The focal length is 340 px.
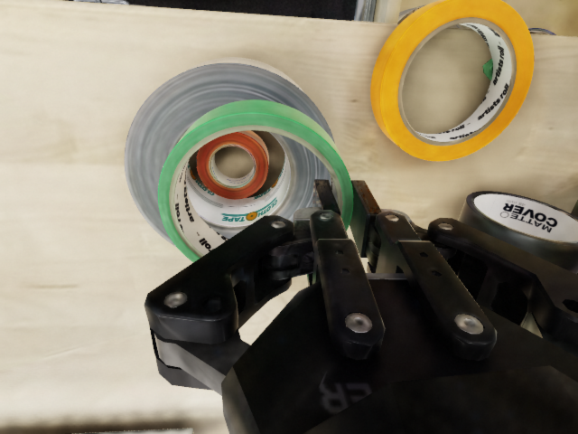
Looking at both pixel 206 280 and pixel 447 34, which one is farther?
pixel 447 34

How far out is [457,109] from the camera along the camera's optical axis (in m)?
0.27

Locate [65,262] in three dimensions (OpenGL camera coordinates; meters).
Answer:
(-0.200, -0.041, -0.304)

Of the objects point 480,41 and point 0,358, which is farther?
point 0,358

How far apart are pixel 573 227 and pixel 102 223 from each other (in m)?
0.38

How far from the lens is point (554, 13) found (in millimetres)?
377

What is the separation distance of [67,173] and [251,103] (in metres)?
0.20

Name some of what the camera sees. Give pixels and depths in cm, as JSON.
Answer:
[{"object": "orange tape", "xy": [496, 24], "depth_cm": 21.6}, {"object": "red tape", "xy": [229, 184], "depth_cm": 26.3}, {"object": "green tape", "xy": [296, 122], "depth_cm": 13.9}]

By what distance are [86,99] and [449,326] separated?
0.27m

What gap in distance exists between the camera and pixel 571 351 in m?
0.09

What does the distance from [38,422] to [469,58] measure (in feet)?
1.92

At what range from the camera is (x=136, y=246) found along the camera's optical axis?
0.30 metres

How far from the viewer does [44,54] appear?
8.94 inches

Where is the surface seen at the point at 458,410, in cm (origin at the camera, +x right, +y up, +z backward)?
(2.1, -2.3, -4.1)

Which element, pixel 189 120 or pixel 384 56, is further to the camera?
pixel 384 56

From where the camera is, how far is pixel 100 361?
36.6cm

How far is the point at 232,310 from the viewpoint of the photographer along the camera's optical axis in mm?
84

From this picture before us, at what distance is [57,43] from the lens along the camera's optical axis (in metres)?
0.23
